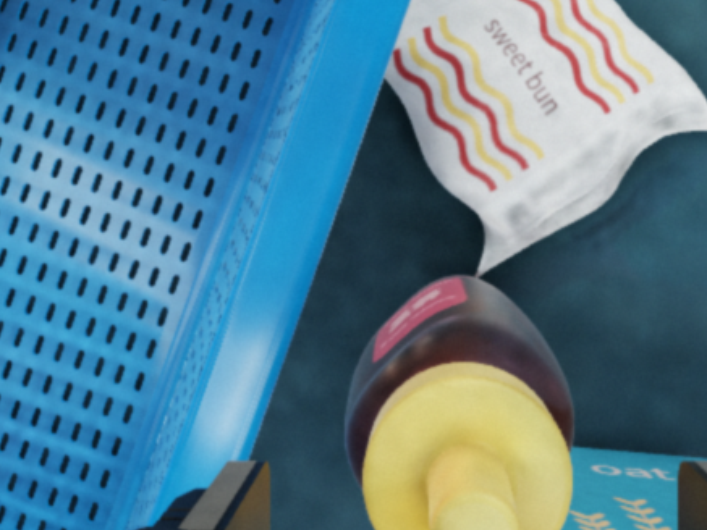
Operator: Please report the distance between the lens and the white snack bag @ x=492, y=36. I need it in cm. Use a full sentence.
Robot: From the lens, the white snack bag @ x=492, y=36 is about 28.4 centimetres away.
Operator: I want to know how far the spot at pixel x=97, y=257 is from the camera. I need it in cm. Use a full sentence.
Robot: The camera sees the spot at pixel x=97, y=257 at a depth of 32.6 centimetres.
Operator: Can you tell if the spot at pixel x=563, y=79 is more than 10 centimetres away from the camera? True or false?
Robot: True.
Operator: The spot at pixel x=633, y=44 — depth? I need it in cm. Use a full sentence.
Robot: Measured from the camera, the spot at pixel x=633, y=44 is 28.5 centimetres away.
